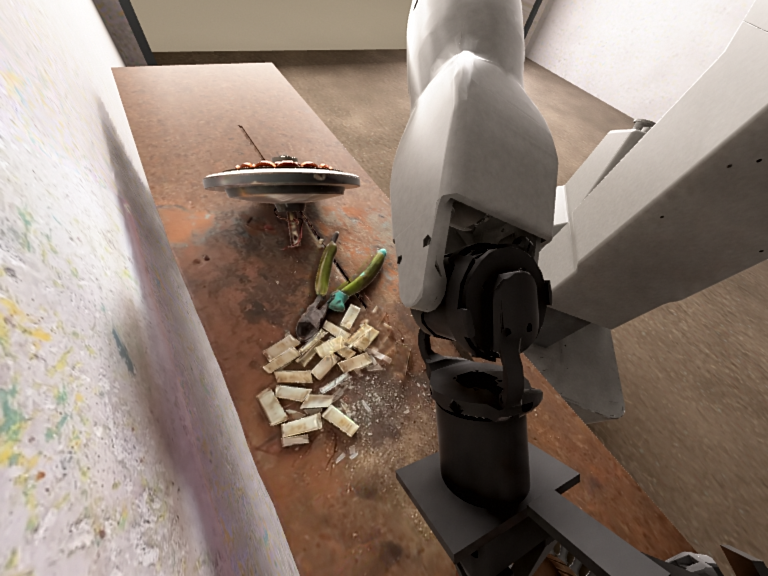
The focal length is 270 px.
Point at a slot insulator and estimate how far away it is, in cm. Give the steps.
Position in the image: (296, 425)
Opposite edges: (282, 430), (320, 420)
Span in the image = √((320 − 282)² + (430 − 420)²) = 39 px
Real span ≈ 4.0 cm
Distance = focal length × real span / span in the image = 270 × 4.0 / 39 = 27.7 cm
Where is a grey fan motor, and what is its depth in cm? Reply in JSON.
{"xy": [277, 185], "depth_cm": 31.8}
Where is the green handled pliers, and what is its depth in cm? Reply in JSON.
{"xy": [304, 332], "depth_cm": 34.8}
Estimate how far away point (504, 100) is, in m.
0.17
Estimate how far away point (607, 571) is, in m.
0.11
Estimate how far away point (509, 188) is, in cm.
16.2
